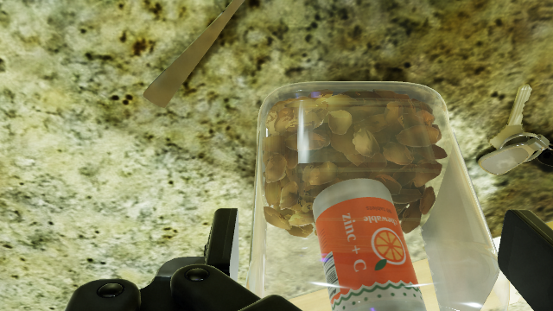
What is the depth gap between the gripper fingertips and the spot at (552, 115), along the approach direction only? Around 142 mm.
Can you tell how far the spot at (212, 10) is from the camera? Around 261 mm.
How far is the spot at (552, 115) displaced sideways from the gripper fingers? 145 mm right.
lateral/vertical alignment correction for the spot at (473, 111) 94 mm right, then 7 mm up.
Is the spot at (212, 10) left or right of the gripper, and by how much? 64 mm left.
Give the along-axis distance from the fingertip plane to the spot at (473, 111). Around 142 mm.
